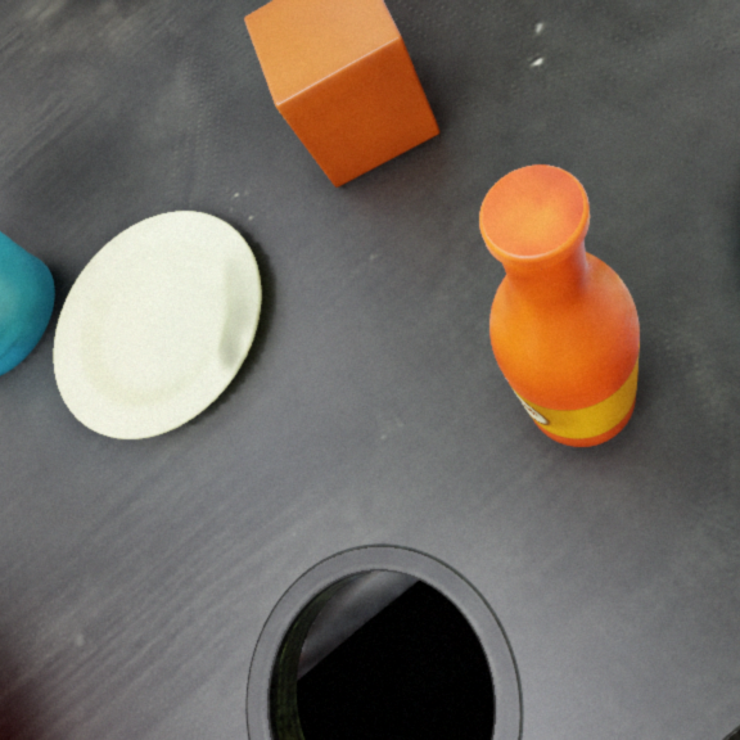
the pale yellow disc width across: 96 millimetres
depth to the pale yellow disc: 249 millimetres
